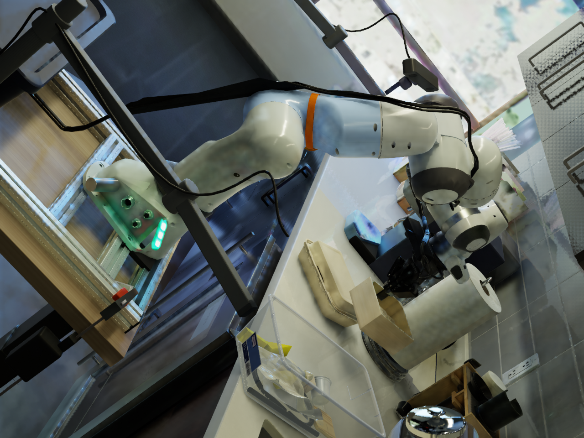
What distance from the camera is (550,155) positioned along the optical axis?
113.73 inches

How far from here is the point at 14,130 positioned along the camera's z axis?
6.625 ft

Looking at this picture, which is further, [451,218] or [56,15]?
[451,218]

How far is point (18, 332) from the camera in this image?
2.188 m

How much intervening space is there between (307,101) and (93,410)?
1048 mm

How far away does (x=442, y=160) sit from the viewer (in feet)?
6.638

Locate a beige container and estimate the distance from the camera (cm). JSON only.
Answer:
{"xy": [322, 284], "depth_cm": 262.3}

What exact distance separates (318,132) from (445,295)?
813mm

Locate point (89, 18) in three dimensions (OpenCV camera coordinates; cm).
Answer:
(-39.3, -38.9, 211.3)

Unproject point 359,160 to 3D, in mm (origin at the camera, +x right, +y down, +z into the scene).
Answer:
(239, -207, 3847)

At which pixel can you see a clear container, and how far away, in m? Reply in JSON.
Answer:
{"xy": [352, 408], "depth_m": 2.259}

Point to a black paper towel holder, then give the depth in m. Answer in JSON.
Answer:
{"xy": [401, 369], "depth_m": 2.777}

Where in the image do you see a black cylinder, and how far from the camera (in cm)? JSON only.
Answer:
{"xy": [492, 414], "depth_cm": 244.7}

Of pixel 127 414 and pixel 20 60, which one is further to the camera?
pixel 127 414

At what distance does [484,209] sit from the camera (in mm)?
2443

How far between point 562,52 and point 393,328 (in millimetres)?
1709

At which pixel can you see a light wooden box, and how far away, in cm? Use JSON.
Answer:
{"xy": [377, 322], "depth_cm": 247.0}

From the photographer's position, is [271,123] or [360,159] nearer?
[271,123]

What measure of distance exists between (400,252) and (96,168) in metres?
1.276

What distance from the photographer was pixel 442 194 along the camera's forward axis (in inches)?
79.82

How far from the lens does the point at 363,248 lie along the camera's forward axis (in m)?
3.155

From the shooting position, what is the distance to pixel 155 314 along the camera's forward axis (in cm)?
329.8
